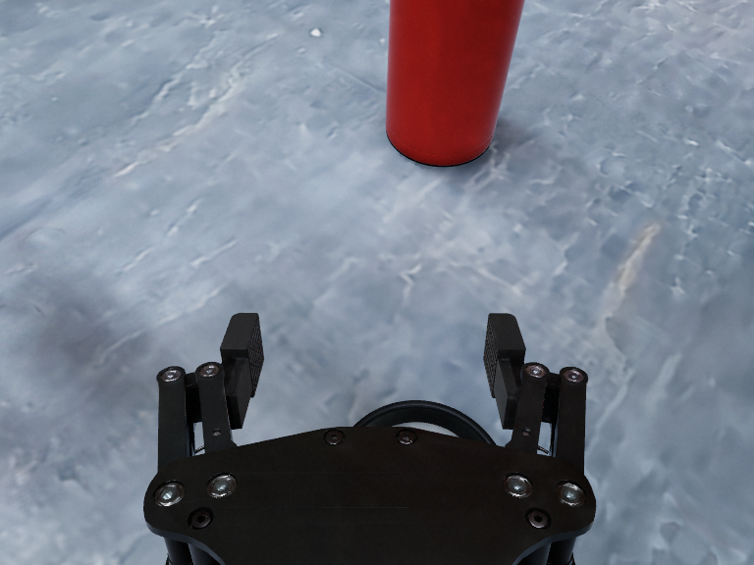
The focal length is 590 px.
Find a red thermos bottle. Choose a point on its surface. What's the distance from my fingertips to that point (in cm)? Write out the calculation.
Where the fingertips would meet: at (373, 339), depth ≈ 18.2 cm
Red thermos bottle: at (435, 101), depth ≈ 30.5 cm
Ahead = object depth - fingertip depth = 30.5 - 18.2 = 12.3 cm
Right of the fingertips ≈ 3.1 cm
Down from the fingertips ≈ -11.1 cm
Straight-line distance = sqrt(ahead^2 + right^2 + down^2) = sqrt(12.3^2 + 3.1^2 + (-11.1)^2) = 16.9 cm
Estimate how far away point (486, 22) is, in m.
0.27
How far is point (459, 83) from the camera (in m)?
0.29
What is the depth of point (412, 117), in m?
0.32
